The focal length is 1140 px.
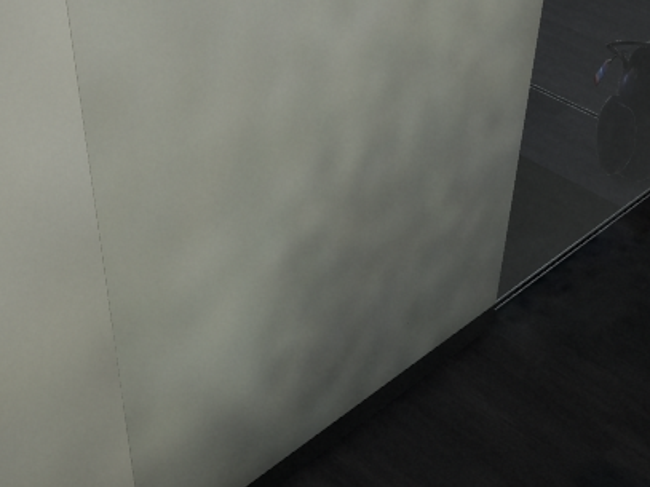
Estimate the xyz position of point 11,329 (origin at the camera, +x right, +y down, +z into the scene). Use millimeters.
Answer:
(-622, 171, 2238)

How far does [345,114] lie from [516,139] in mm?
843

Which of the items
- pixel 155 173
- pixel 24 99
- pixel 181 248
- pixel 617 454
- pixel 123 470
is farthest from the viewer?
pixel 617 454

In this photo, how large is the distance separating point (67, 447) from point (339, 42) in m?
1.10

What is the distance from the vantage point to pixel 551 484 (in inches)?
132.38

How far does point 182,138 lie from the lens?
7.676 ft

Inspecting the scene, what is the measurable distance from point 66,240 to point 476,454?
1678mm

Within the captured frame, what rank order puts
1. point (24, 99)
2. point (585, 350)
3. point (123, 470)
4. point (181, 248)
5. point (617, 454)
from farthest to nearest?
1. point (585, 350)
2. point (617, 454)
3. point (123, 470)
4. point (181, 248)
5. point (24, 99)

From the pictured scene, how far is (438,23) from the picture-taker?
2810 millimetres

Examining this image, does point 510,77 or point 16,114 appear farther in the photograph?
point 510,77

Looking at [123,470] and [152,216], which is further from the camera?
[123,470]

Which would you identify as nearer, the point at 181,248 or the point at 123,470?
the point at 181,248

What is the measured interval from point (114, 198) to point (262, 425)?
3.438ft

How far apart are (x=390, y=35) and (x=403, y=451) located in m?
1.35

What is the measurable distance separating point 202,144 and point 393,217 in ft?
2.75

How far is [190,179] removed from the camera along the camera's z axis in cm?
241.8

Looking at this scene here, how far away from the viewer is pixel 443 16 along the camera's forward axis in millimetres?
2812

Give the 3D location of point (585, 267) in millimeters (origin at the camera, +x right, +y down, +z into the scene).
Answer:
(929, 86, 4129)

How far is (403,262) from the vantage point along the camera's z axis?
324.0cm

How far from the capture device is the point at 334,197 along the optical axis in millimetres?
2839

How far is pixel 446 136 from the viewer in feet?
10.13

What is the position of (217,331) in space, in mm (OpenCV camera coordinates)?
(-259, 212, 2748)

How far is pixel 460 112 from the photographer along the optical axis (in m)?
3.08
